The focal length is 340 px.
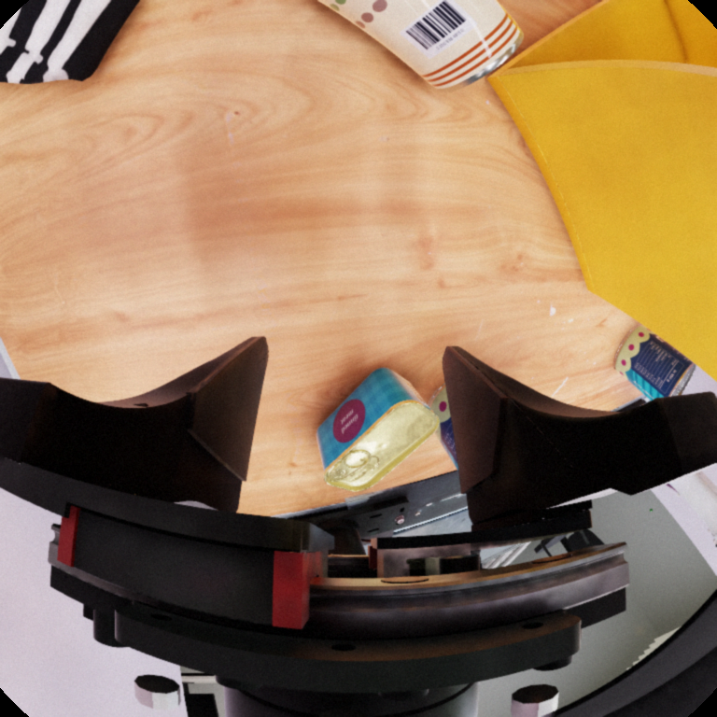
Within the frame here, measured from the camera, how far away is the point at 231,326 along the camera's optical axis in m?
0.210

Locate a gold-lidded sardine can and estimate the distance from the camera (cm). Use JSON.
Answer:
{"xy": [357, 424], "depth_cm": 24.5}

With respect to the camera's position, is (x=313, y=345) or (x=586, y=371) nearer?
(x=313, y=345)

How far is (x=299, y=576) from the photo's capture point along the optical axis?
1.01 inches

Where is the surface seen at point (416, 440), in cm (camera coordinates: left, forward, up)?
(-4.6, 25.7, -6.5)

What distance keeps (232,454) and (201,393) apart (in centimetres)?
3.5

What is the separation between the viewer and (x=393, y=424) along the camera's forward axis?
0.781 feet

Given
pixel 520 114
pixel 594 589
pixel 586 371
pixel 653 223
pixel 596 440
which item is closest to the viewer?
pixel 594 589

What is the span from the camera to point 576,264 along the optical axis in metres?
0.273

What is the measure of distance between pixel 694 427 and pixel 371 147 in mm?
200

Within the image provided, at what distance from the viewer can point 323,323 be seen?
0.230 metres

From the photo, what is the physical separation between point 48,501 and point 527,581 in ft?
0.192

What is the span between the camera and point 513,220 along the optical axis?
22.8cm

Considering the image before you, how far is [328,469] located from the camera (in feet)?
0.789

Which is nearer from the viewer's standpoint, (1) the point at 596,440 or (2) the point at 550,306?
(1) the point at 596,440

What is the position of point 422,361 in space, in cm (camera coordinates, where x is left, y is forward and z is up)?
(-5.4, 27.9, -0.3)

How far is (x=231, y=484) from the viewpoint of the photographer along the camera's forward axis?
0.113 metres

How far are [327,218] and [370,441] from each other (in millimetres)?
156
